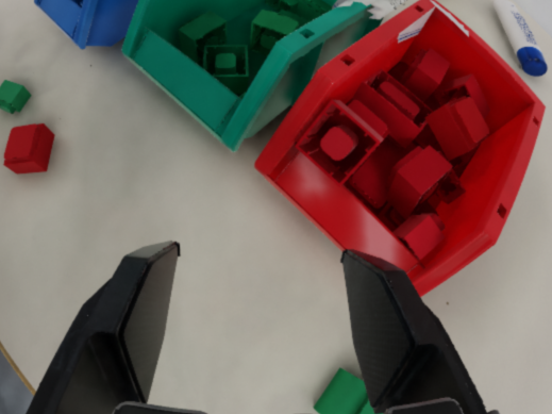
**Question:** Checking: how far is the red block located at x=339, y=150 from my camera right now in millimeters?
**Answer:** 151

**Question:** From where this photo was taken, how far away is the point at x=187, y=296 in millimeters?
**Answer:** 180

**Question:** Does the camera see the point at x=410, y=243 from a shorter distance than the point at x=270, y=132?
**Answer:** yes

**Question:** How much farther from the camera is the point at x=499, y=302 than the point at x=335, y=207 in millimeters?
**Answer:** 39

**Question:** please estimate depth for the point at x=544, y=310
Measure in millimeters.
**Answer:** 210

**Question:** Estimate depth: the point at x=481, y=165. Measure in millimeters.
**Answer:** 191

